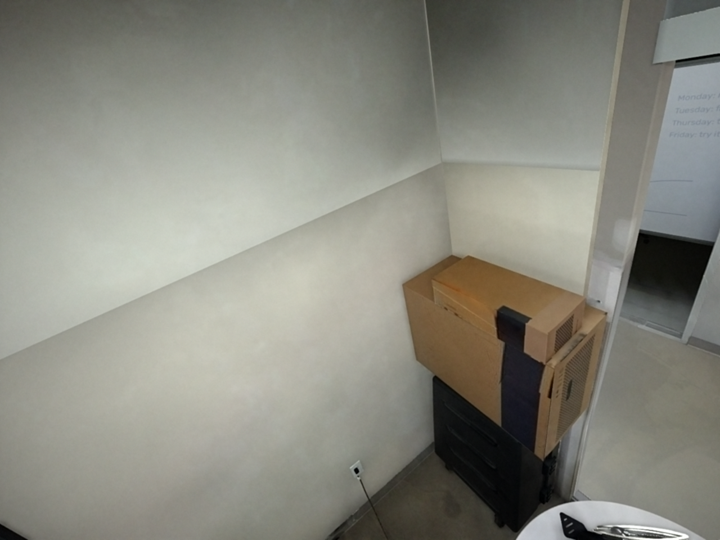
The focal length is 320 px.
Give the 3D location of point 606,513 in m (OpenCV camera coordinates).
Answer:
(0.957, 0.944, 1.233)

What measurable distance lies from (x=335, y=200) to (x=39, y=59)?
850mm

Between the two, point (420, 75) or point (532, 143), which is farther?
point (420, 75)

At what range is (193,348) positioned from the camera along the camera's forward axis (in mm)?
1128

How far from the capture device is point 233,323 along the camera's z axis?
1.180m

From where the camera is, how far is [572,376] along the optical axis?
1127mm

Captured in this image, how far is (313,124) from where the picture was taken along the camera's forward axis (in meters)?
1.110

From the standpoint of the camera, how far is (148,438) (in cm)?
114.1

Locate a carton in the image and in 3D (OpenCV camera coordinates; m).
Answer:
(558,314), at (0.625, 0.141, 1.001)

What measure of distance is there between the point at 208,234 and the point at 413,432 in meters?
1.787

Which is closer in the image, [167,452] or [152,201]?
[152,201]

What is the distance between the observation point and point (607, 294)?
3.699 feet

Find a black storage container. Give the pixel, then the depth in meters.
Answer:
(502, 477), 1.590 meters

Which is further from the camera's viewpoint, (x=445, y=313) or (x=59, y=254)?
(x=445, y=313)

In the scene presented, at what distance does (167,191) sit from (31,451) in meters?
0.887

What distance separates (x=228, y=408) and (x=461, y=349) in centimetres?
100.0

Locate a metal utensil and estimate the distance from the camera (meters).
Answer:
(682, 535), 1.126 meters

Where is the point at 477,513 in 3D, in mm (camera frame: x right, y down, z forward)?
(708, 1472, 1917)

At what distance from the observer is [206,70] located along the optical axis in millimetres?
901

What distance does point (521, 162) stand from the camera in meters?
1.172
